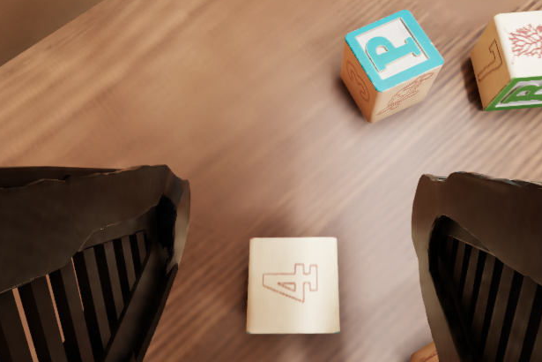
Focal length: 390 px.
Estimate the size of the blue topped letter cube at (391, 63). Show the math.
Actual span: about 4.2 cm
Edge pixels: (345, 85), (433, 44)
Apparent span = sqrt((433 - 345)^2 + (85 - 44)^2) = 97 px
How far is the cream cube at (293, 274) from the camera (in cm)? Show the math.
Actual span: about 3.0 cm
Edge pixels: (293, 237), (293, 333)
Apparent span = 333 - 237 = 96 px
Depth = focal length * actual span / apparent span = 390 * 3.0 / 96 = 12.2 cm
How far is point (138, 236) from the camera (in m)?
0.07
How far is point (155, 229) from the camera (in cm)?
7.2
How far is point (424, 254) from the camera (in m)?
0.07
